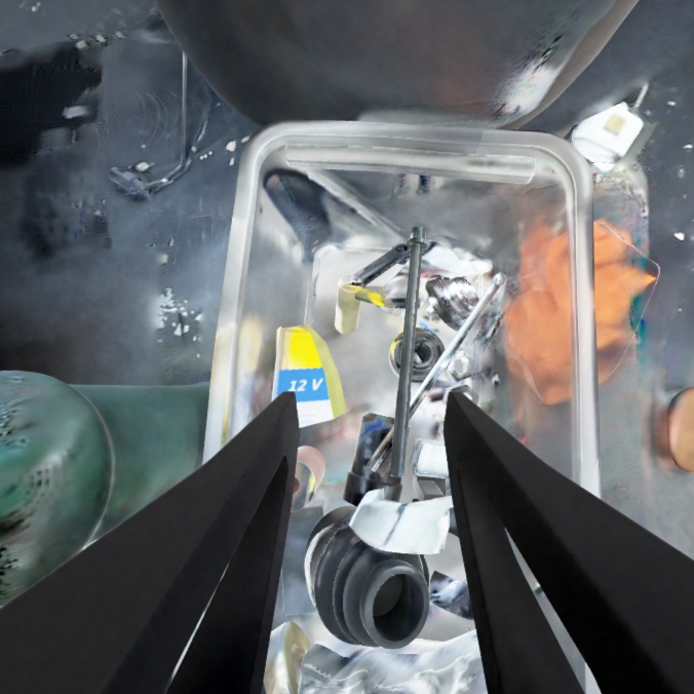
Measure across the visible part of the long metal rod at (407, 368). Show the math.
Real size ≈ 17.2 cm
Edges: (400, 477), (418, 226)
Apparent size = √((418 - 400)² + (477 - 226)²) = 252 px
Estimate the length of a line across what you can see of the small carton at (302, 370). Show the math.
Real size ≈ 5.9 cm
Edges: (293, 326), (313, 423)
Apparent size = √((313 - 293)² + (423 - 326)²) = 99 px
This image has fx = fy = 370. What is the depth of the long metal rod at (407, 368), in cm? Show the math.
Distance from the camera = focal length · real size / apparent size = 370 · 17.2 / 252 = 25.3 cm
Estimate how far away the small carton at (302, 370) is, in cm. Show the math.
Distance from the camera = focal length · real size / apparent size = 370 · 5.9 / 99 = 22.1 cm
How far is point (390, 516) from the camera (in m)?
0.218
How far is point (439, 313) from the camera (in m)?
0.278
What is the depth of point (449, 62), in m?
0.180
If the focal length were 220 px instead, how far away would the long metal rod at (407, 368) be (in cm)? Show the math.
Distance from the camera = focal length · real size / apparent size = 220 · 17.2 / 252 = 15.0 cm
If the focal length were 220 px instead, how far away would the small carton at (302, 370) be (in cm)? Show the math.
Distance from the camera = focal length · real size / apparent size = 220 · 5.9 / 99 = 13.1 cm
